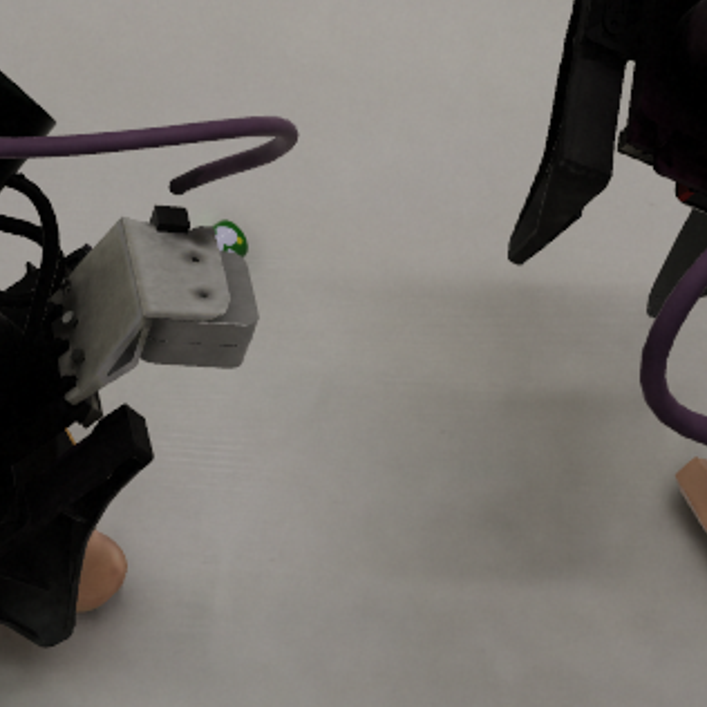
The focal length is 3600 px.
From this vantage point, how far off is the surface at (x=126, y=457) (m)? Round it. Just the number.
1.3
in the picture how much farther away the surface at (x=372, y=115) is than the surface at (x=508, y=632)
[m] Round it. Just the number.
0.2
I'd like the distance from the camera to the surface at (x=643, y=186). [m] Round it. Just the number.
1.6
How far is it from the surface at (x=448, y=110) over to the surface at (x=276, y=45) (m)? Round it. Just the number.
0.1
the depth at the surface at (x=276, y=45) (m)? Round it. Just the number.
1.7
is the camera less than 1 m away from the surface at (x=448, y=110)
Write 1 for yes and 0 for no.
0
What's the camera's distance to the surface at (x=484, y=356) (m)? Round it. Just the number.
1.5
